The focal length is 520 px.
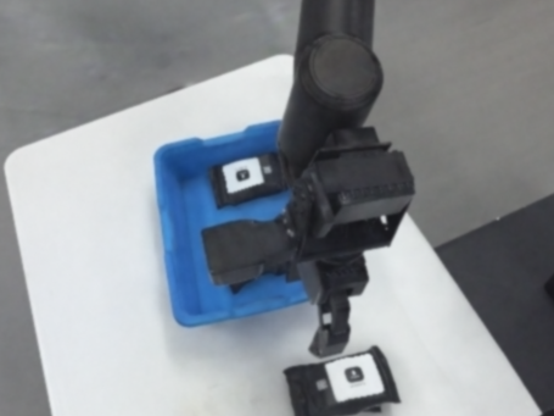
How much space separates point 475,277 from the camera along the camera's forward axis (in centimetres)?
130.9

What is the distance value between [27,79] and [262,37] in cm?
99.7

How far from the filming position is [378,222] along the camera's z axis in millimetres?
500

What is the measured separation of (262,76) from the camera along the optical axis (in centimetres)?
103.6

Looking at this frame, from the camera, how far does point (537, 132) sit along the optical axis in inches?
72.88

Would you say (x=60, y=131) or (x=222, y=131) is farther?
(x=60, y=131)

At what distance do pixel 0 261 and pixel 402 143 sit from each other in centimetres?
143.3

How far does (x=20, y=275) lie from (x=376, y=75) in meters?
1.60

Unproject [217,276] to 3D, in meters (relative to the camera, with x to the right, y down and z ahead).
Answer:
(-0.051, 0.058, 0.447)

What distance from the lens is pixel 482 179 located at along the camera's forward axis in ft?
5.79

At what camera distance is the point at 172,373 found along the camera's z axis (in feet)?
2.44

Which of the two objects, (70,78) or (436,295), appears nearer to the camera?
(436,295)

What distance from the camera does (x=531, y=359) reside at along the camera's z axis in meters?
1.19

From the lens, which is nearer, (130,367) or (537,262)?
(130,367)

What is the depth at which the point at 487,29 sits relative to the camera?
2140 millimetres

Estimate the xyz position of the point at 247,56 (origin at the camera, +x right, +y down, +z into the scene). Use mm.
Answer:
(-121, -623, 2160)

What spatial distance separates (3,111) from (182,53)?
0.75m
